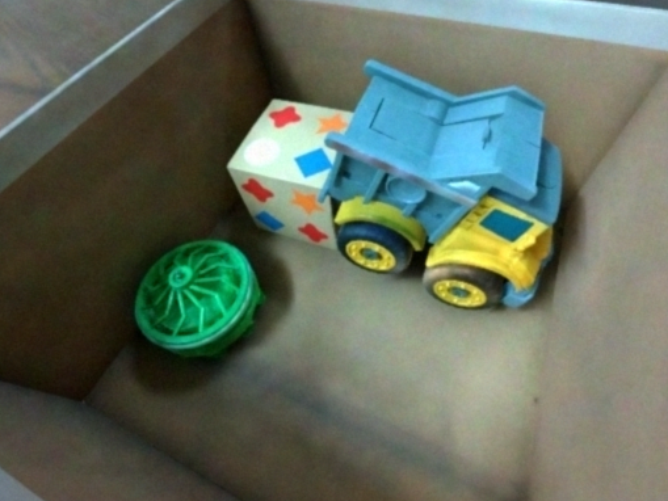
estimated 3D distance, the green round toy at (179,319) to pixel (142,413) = 4 centimeters
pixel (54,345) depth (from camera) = 15 centimeters
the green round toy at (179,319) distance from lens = 16 centimeters
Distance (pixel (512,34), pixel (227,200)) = 16 centimeters
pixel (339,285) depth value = 18 centimeters
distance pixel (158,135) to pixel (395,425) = 15 centimeters
